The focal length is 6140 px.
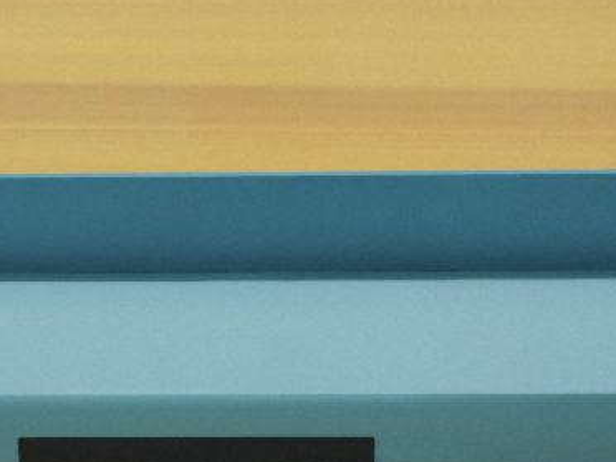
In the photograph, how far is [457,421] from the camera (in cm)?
50.8

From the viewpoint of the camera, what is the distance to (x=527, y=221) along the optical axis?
1.915ft

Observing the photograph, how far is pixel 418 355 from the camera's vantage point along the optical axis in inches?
21.92

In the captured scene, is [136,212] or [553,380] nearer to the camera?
[553,380]

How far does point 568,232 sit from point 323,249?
0.02 metres

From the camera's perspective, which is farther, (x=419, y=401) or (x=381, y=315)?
(x=381, y=315)

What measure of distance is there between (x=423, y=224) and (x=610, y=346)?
0.03 metres

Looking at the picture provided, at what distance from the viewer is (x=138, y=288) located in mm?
582

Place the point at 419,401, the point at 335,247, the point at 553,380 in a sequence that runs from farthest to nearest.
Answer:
the point at 335,247
the point at 553,380
the point at 419,401

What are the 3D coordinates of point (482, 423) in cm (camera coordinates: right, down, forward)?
(1.4, 1.6, 50.8)

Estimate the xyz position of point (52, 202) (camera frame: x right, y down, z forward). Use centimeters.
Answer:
(-2.5, -0.3, 58.8)

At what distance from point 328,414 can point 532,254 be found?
7.8 cm

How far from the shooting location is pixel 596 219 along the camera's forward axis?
1.912 ft

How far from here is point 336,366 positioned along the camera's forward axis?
55.4 cm

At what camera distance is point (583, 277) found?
58.1cm

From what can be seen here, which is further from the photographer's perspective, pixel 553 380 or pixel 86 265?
pixel 86 265

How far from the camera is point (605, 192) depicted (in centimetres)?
58.2

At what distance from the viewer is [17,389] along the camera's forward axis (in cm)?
55.0

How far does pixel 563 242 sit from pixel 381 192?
0.02 metres

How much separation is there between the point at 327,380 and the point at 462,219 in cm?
4.0

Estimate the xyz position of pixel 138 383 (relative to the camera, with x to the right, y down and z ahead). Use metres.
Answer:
(-0.015, 0.014, 0.551)

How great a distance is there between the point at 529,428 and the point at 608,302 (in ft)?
0.22

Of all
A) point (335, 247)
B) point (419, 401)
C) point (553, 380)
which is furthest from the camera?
point (335, 247)
